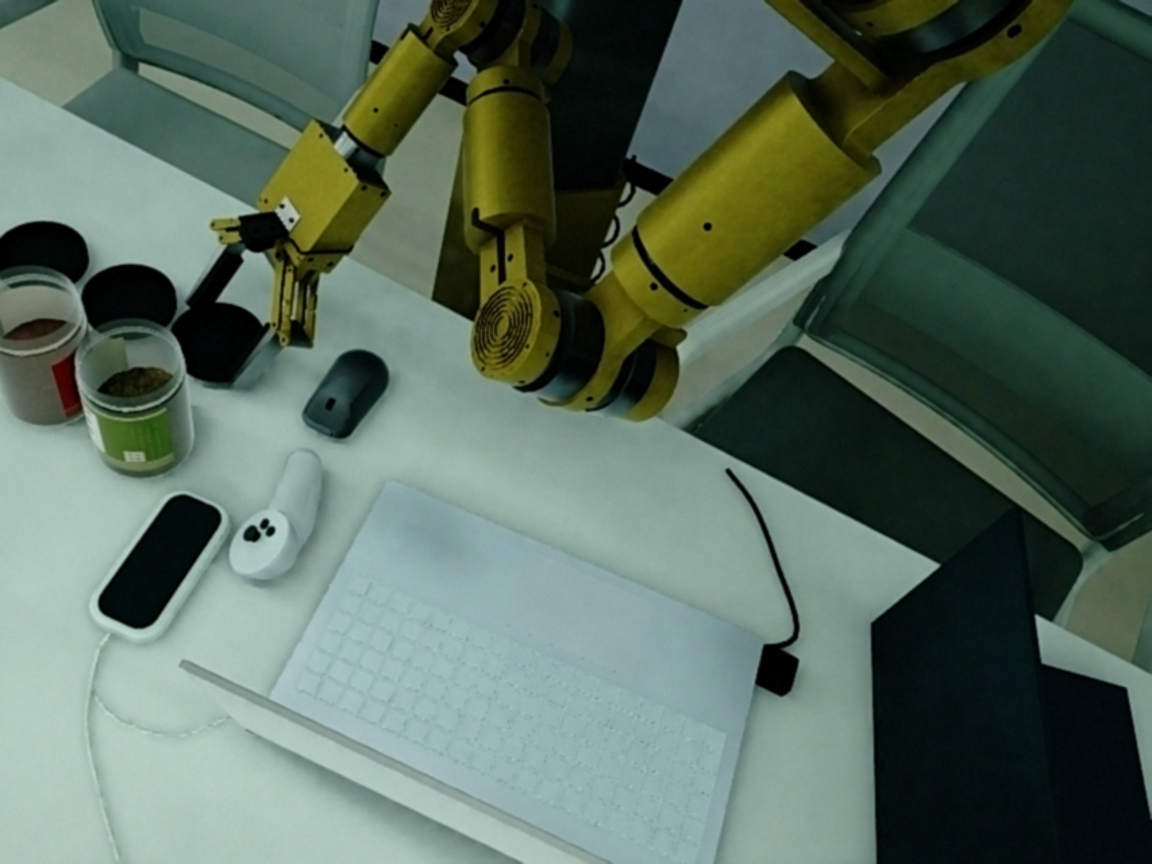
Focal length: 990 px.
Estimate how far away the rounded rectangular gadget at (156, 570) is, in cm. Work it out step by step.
Real span ~ 13.0 cm
Edge pixels: (114, 633), (205, 498)
Span in the image = sqrt((205 - 114)**2 + (633 - 498)**2) = 163 px
Depth = focal length * real span / span in the image = 990 * 13.0 / 163 = 79.0 cm
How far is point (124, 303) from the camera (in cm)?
94.3
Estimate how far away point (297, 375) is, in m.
0.930
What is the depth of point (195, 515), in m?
0.814
